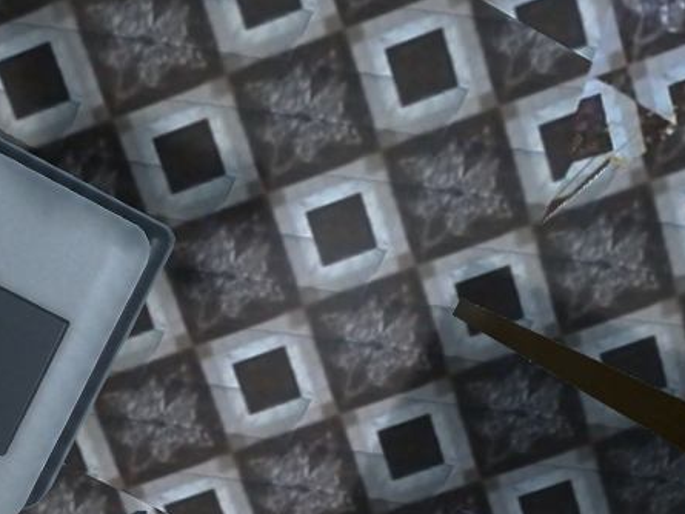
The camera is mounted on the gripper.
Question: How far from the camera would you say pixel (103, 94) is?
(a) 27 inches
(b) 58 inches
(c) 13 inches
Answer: (a) 27 inches

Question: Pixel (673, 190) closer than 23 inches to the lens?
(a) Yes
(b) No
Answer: (b) No

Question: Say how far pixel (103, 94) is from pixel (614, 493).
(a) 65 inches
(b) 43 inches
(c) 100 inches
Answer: (b) 43 inches

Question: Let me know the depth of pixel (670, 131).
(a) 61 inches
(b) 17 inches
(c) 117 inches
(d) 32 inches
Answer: (d) 32 inches

